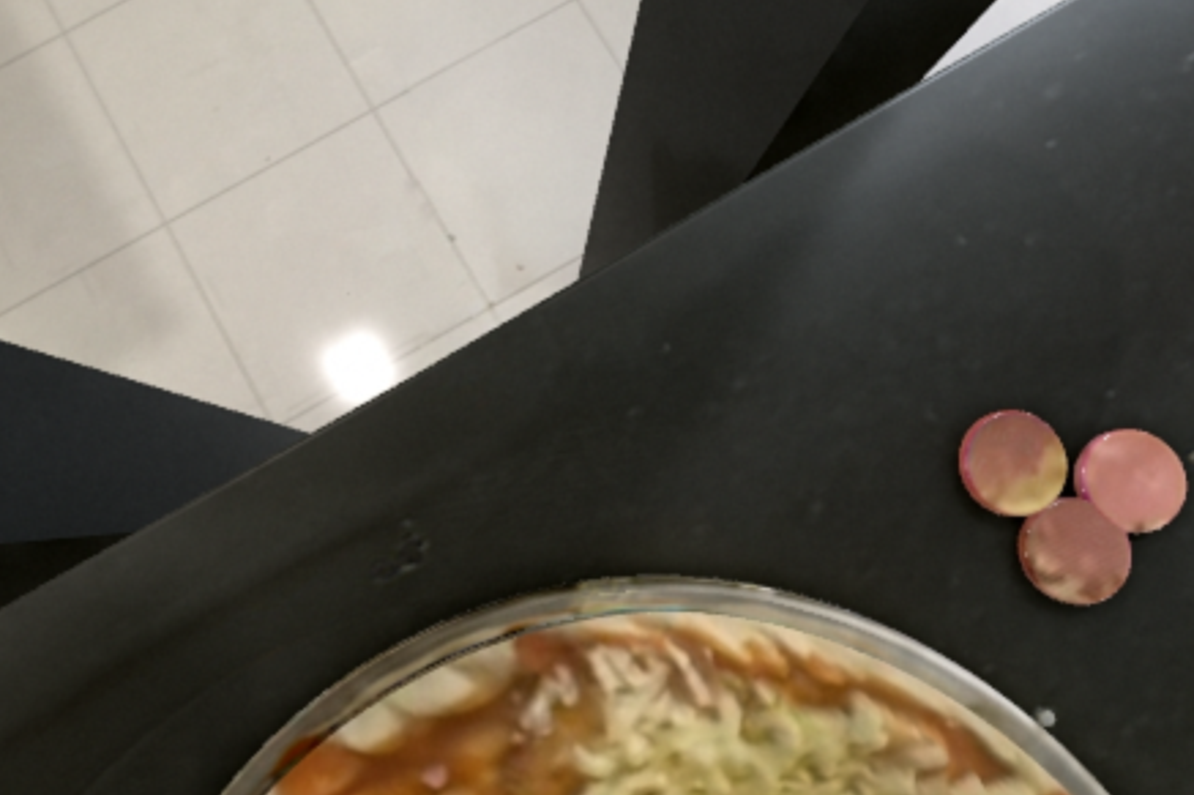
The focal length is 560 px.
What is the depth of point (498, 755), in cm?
16.3
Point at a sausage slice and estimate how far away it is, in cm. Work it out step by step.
Position in the image: (1031, 468)
Endpoints: (1013, 409), (1013, 516)
Span in the image = 516 − 409 = 107 px
Actual span ≈ 3.6 cm
Depth = focal length × actual span ÷ span in the image = 560 × 3.6 ÷ 107 = 18.8 cm
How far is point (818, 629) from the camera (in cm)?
18.1
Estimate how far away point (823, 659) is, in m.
0.17
